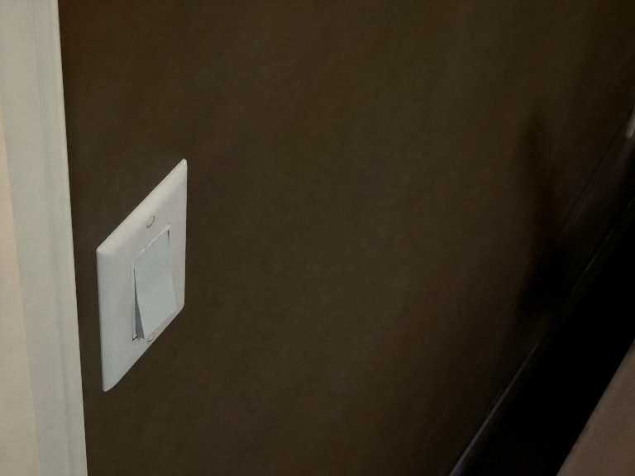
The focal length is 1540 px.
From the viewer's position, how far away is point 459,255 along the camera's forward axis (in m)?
1.48

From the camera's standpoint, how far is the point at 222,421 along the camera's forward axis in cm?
104.3

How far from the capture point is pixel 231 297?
945 millimetres

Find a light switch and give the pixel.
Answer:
[147,284]

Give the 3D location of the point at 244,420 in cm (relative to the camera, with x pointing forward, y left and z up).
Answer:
(108.9, 5.2, -12.9)

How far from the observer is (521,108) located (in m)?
1.42

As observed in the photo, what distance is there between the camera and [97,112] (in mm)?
676

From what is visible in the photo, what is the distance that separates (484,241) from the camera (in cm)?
155.2

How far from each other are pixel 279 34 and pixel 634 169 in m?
1.55

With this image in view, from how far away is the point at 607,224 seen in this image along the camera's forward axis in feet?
7.54

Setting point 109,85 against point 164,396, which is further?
point 164,396

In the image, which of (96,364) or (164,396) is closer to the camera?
(96,364)

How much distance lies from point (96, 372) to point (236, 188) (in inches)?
5.29

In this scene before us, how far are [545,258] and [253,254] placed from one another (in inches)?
41.00

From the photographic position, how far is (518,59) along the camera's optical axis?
1325 mm

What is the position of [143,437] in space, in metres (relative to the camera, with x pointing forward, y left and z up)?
(0.919, 0.104, -0.119)

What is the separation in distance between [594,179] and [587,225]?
14.4 centimetres

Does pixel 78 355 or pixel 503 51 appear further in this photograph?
pixel 503 51
